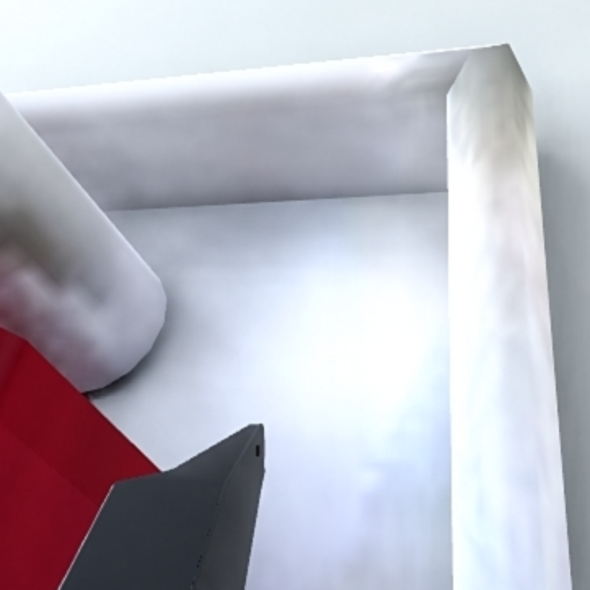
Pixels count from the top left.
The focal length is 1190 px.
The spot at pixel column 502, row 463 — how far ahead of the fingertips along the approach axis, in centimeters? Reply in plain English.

3.0 cm from the fingertips.

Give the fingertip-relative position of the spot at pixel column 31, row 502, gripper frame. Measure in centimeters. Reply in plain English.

Move 6.8 cm to the left, 2.2 cm down and 3.2 cm forward.

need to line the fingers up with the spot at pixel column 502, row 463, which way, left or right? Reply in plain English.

right

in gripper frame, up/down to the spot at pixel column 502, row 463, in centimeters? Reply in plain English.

You need 1.5 cm down.

